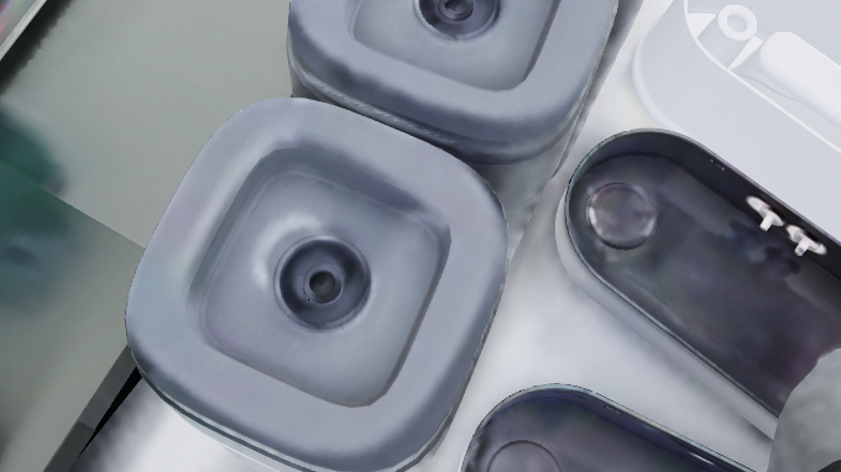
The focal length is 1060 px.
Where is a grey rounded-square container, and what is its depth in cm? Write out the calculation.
Position in the image: (320, 284)
Opposite edges: (244, 456), (391, 127)
Apparent size = √((391 - 244)² + (456 - 127)²) = 360 px
Real size ≈ 8.0 cm
Distance = focal length × real size / apparent size = 1060 × 8.0 / 360 = 23.6 cm
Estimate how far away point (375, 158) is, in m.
0.245
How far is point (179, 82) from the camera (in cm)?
40.6
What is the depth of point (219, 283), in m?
0.245
